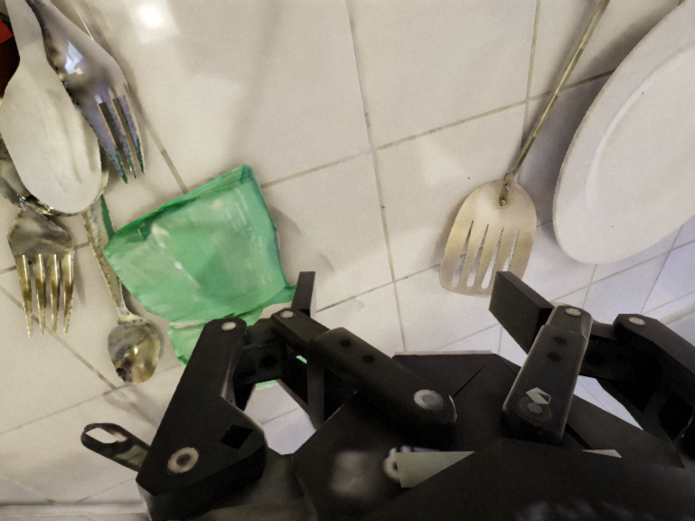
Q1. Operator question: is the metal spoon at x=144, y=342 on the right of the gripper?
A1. No

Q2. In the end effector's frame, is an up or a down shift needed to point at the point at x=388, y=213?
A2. Up

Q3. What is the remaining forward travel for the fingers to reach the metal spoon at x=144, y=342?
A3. 3.8 cm

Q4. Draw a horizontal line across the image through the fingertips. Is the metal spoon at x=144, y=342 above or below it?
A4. Below

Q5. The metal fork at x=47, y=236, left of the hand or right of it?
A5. Left

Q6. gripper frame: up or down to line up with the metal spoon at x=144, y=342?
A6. Down

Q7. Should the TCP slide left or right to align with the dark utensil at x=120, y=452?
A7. Left

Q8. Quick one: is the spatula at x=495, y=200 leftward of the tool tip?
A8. No

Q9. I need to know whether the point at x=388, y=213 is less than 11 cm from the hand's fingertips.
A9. Yes

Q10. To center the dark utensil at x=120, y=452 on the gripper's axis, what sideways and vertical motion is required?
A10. 18.0 cm left / 13.3 cm down

